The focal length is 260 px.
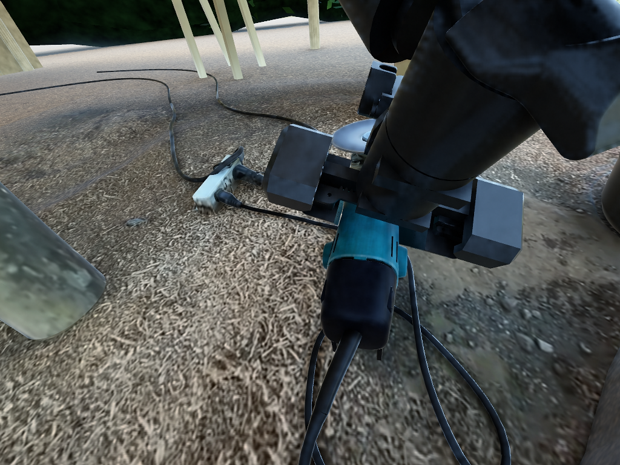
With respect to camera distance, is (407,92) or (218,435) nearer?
(407,92)

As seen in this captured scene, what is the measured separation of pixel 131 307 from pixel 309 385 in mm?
211

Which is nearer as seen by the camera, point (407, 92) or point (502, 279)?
point (407, 92)

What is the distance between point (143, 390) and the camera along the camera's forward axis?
22.9 cm

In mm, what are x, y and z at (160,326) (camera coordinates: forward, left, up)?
(267, 155, -98)

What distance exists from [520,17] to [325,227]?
0.275 m

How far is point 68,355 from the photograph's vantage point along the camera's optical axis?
25.2 cm

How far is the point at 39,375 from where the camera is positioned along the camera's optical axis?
24.3cm

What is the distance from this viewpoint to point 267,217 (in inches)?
14.35

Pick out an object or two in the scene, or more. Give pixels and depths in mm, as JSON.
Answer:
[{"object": "black electrical plug", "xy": [252, 175], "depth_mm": 409}, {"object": "black extension cord", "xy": [259, 115], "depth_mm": 659}]

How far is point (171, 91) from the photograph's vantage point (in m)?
1.088

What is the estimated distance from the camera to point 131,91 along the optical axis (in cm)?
117.5

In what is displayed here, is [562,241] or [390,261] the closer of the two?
[390,261]

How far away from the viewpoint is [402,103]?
4.25 inches

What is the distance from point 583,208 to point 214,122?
76.8 centimetres

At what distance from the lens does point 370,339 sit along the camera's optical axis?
0.170m

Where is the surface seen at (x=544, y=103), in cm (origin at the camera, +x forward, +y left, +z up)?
(6.9, -6.3, 3.5)

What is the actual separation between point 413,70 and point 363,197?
8.3 centimetres
